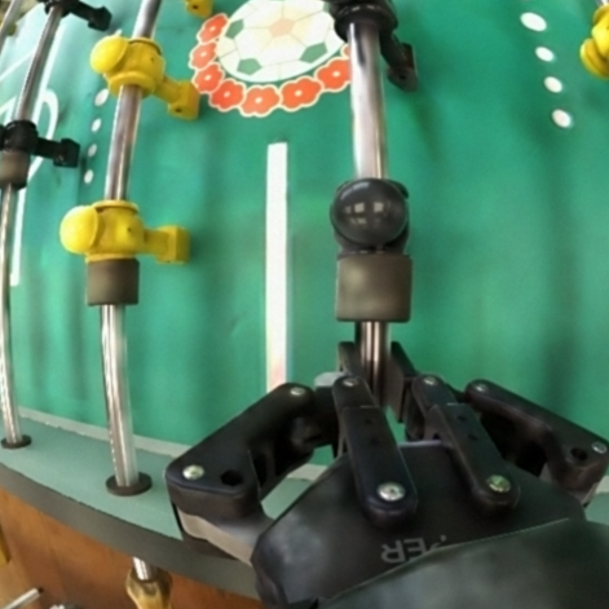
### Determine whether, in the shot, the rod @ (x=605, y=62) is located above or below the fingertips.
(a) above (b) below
(a) above

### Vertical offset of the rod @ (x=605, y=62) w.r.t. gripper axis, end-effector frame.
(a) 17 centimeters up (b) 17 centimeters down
(a) 17 centimeters up

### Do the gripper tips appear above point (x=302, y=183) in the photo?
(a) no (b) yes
(a) no

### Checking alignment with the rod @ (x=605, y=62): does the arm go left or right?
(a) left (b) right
(b) right

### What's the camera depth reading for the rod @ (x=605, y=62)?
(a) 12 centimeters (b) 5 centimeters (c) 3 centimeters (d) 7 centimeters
(a) 12 centimeters

